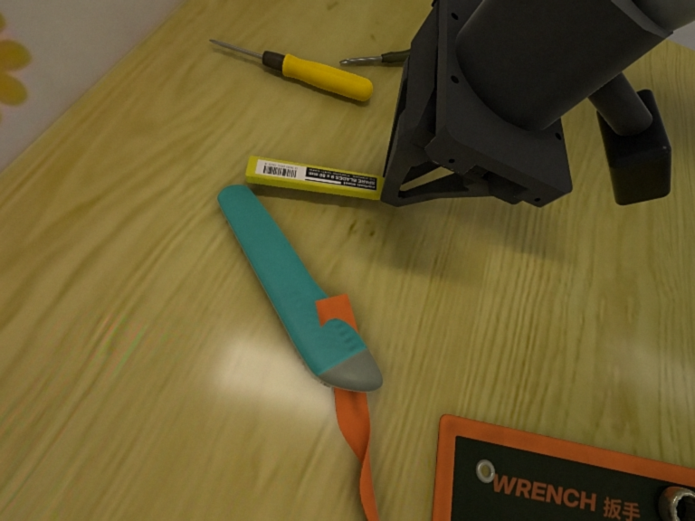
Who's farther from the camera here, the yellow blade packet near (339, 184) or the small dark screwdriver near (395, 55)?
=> the small dark screwdriver
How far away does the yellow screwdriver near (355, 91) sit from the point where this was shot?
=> 273 mm
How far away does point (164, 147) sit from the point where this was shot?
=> 240 mm
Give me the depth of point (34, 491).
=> 159 mm
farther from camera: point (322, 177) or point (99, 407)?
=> point (322, 177)
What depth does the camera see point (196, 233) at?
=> 220 mm
